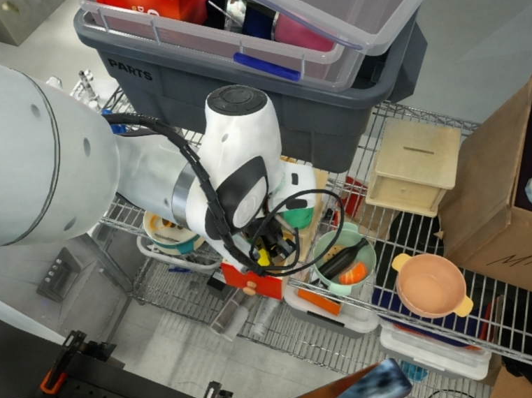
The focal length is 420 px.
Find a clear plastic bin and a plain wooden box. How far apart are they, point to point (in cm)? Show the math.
Clear plastic bin: at (245, 47), depth: about 70.2 cm
Plain wooden box: at (429, 170), depth: about 80.1 cm
Gap in the image plane: about 39.6 cm
Depth gap = 80.1 - 70.2 = 9.9 cm
Straight-line distance = sqrt(gap in the image plane^2 + depth gap^2) = sqrt(39.6^2 + 9.9^2) = 40.8 cm
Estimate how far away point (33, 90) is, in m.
0.238
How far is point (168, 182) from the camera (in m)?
0.464
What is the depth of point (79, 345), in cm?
72.1
